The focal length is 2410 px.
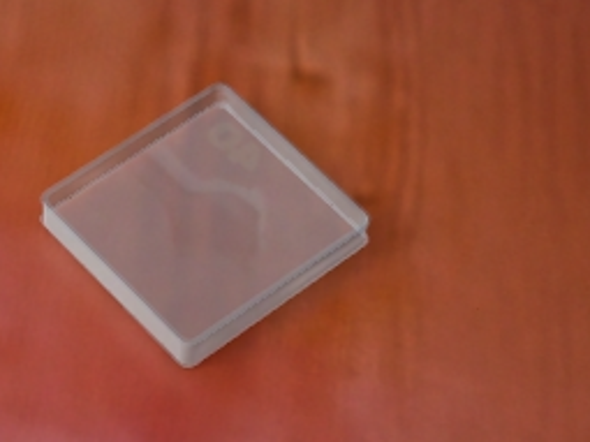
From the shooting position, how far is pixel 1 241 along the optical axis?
2.212 ft

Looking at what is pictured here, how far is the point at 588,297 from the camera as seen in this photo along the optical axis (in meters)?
0.676

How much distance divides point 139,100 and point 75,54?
1.02 inches

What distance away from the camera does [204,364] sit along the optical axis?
654mm

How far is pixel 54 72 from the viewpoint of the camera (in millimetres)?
712

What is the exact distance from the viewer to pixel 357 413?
0.648 meters

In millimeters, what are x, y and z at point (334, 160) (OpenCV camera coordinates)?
(11, -17, 699)

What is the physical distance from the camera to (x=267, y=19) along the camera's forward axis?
73.0 centimetres

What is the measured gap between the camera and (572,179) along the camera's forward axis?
2.300 ft

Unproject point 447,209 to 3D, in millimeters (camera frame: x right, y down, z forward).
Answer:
(43, -3, 691)

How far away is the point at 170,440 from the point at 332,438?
0.043m

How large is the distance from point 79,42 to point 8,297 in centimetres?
9.5

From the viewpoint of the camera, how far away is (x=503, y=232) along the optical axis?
68.8 centimetres
